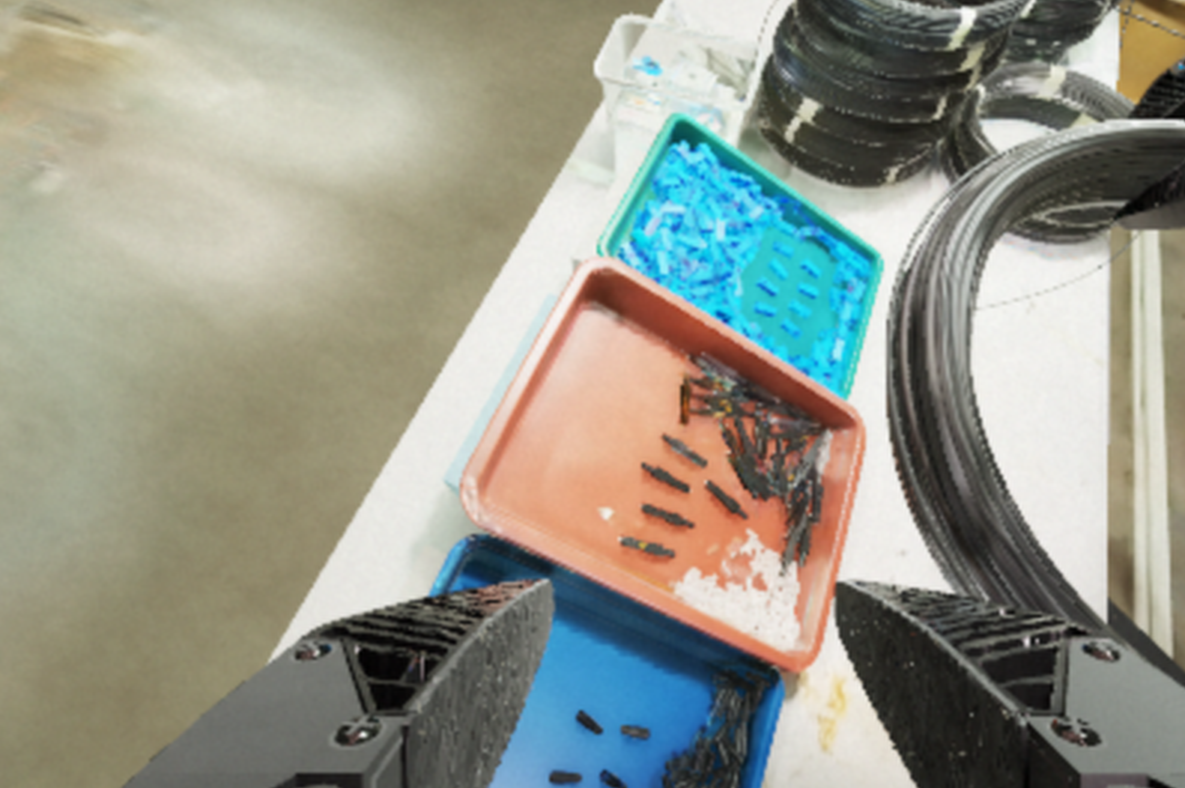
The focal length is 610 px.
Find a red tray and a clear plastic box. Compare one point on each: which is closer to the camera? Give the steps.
Red tray: at (589, 368), depth ≈ 58.5 cm
Clear plastic box: at (726, 76), depth ≈ 76.4 cm
Comparison: 58.5 < 76.4
Answer: red tray
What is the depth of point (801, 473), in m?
0.639
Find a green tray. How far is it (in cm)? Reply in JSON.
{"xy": [693, 135], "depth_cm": 70.3}
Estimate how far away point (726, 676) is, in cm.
54.6
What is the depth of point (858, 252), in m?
0.763
